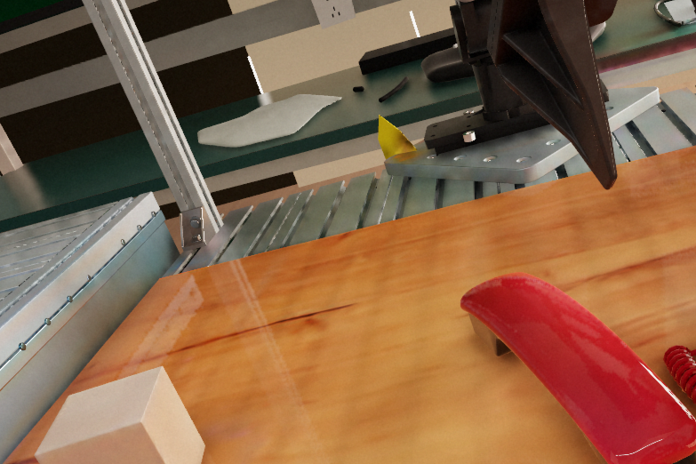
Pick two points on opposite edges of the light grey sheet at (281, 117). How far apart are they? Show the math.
Physical span: about 26.6 cm
Edge pixels: (203, 143), (339, 99)
Apparent span = sqrt((339 - 203)^2 + (143 - 99)^2) = 143 px
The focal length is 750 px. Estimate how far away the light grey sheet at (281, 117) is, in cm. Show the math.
Distance from the camera = focal length * physical span / apparent span = 750 * 26.6 / 143 = 139.5 cm
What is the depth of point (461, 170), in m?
0.76
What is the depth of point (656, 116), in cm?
76.3
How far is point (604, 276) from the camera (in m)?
0.50
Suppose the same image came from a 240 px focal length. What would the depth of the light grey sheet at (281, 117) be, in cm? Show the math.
Distance from the camera = focal length * physical span / apparent span = 240 * 26.6 / 143 = 44.6 cm
